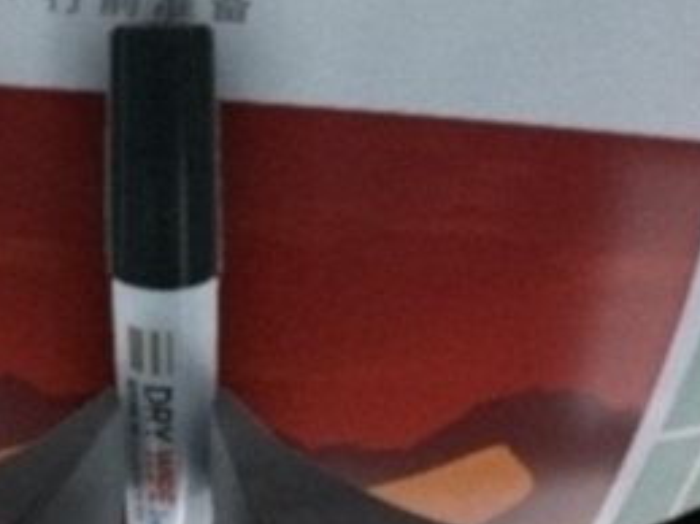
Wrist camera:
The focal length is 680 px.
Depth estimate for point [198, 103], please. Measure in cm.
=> 8.6 cm.
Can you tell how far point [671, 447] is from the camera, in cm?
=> 16.1 cm.
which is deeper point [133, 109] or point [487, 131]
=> Point [487, 131].
